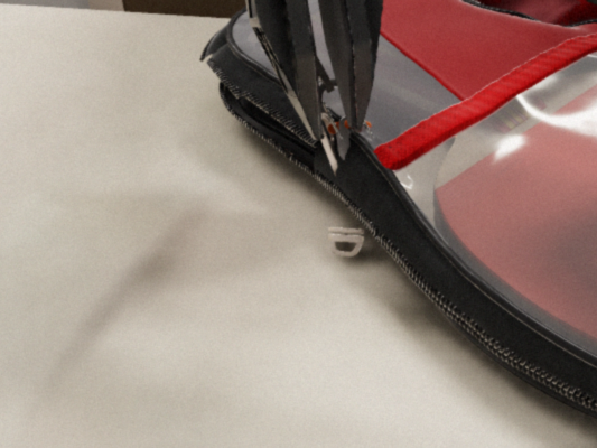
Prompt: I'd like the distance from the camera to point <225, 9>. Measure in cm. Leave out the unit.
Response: 144.6

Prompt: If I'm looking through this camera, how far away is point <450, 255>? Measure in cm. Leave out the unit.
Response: 26.8

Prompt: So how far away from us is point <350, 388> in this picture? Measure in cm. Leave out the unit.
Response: 26.5

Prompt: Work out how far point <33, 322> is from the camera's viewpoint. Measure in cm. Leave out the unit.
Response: 29.6

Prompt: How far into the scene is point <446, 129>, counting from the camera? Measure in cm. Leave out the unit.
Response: 31.0

